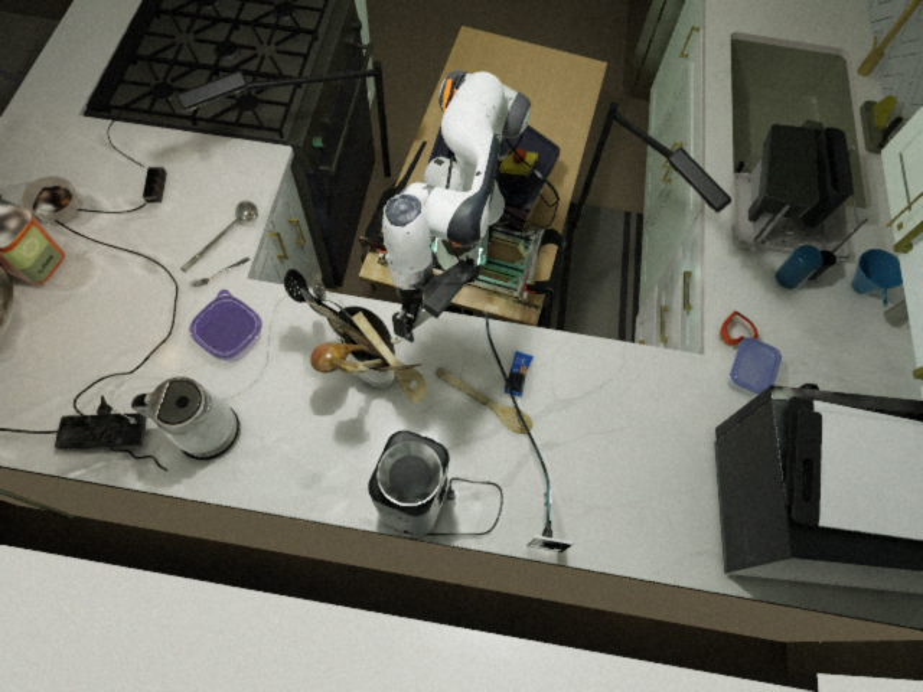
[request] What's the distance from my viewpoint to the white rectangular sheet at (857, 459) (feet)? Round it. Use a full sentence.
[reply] From the viewpoint of this photo, the white rectangular sheet at (857, 459) is 4 ft away.
